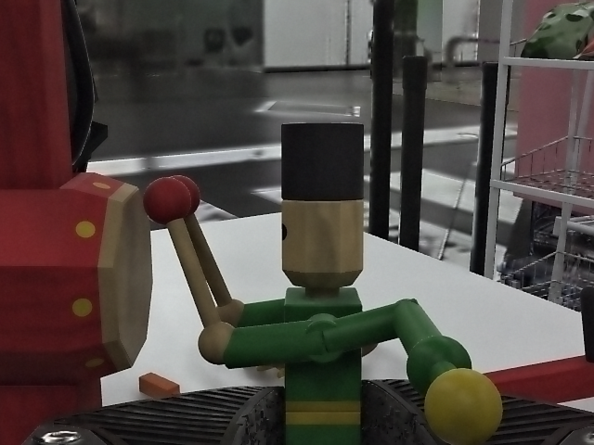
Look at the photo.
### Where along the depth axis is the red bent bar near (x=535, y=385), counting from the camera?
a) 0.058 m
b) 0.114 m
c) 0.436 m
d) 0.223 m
c) 0.436 m

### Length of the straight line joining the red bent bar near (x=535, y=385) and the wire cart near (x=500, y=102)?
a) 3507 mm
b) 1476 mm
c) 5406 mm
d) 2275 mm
b) 1476 mm

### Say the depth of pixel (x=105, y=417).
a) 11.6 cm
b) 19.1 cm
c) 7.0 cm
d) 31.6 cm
a) 11.6 cm

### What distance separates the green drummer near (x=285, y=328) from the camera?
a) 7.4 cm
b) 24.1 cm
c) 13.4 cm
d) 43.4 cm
c) 13.4 cm

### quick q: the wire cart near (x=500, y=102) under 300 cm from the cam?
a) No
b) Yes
b) Yes

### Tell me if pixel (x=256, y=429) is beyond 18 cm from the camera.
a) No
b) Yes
a) No

